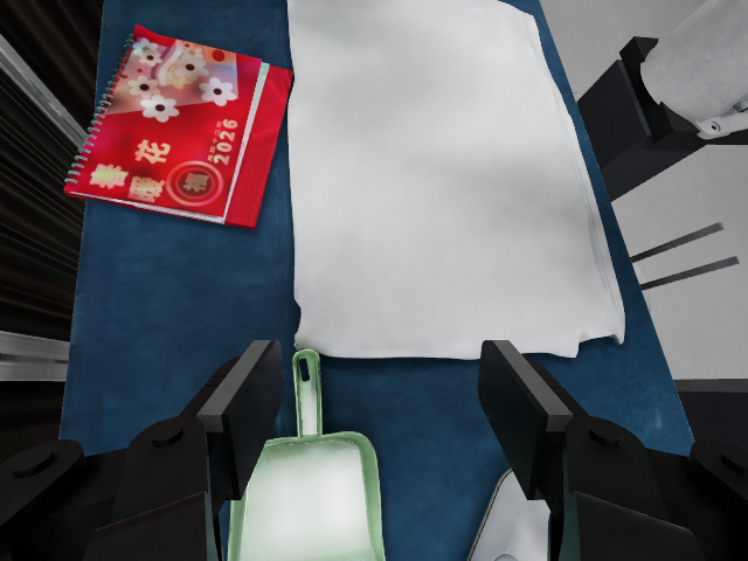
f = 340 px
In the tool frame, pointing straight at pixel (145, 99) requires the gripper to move up.
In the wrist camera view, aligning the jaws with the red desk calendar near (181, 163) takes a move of 19.6 cm to the left and 7.3 cm up.
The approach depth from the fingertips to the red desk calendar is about 27.1 cm.
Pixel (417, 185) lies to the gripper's right.
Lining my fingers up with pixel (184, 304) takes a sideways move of 17.9 cm to the left.
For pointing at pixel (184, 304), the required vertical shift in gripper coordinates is down.
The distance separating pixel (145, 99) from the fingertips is 41.0 cm.
